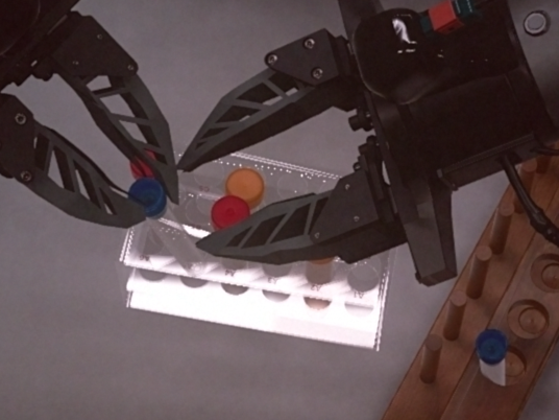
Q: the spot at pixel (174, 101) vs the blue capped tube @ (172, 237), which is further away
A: spot at pixel (174, 101)
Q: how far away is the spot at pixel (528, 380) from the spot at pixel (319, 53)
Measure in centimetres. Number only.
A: 23.7
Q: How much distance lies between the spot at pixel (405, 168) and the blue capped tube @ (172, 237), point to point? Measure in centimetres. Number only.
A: 13.2
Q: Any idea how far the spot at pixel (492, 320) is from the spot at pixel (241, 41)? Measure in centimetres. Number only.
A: 27.2
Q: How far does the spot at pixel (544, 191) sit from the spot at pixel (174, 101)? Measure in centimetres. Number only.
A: 23.4
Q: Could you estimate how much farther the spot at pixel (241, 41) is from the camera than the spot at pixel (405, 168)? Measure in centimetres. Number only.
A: 35.0
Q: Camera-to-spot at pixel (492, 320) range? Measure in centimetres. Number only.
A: 90.5
